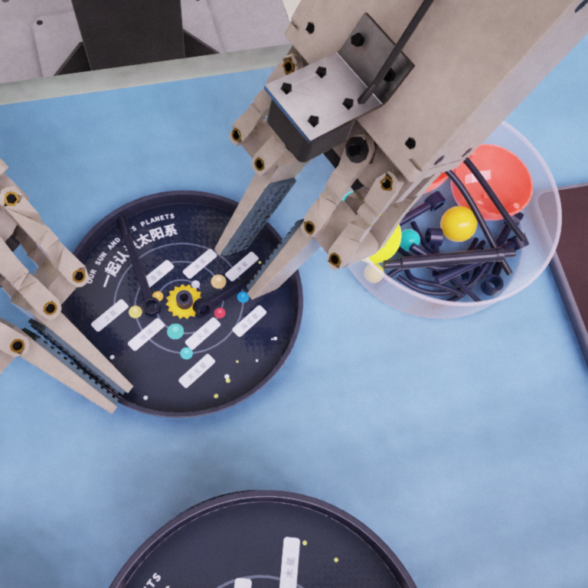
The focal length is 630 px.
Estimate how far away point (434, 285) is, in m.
0.360
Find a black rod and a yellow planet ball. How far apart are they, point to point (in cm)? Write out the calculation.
Black rod: at (451, 258), depth ≈ 35.2 cm
Yellow planet ball: at (457, 219), depth ≈ 36.0 cm
Offset across the image ≈ 2.3 cm
Depth offset = 36.0 - 35.2 = 0.8 cm
Total distance = √(offset across the image² + depth offset²) = √(2.3² + 0.8²) = 2.4 cm
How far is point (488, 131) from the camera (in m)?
0.244
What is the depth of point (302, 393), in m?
0.339
